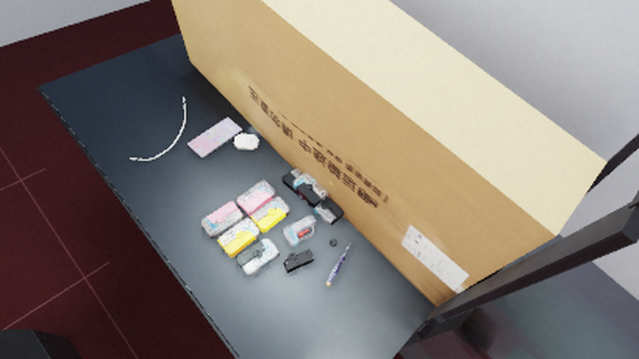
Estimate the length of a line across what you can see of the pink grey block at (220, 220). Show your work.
Physical size ≈ 9.1 cm
Edges: (206, 230), (238, 209)
Apparent size = √((238 - 206)² + (230 - 209)²) = 38 px
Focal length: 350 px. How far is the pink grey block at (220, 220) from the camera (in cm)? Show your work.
Depth = focal length × physical size / apparent size = 350 × 9.1 / 38 = 83.8 cm
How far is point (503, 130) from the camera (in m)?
0.570
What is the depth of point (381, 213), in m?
0.801
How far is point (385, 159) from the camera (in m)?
0.665
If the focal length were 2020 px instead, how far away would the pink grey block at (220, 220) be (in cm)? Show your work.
Depth = focal length × physical size / apparent size = 2020 × 9.1 / 38 = 483.7 cm
